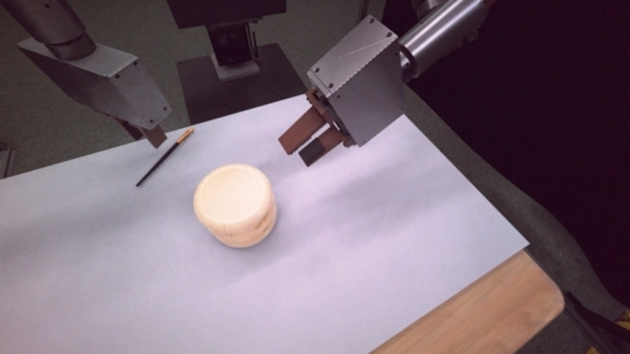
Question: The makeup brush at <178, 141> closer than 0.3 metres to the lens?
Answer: No.

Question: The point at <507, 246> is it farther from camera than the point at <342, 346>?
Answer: Yes.

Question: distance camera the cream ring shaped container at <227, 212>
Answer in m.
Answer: I'd say 0.290 metres.

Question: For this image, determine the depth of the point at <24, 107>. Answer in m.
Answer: The camera is 1.338 metres from the point at <24, 107>.

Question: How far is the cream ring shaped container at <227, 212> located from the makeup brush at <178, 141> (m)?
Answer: 0.260 metres or so.

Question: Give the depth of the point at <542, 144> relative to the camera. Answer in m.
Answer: 1.033 metres from the camera.

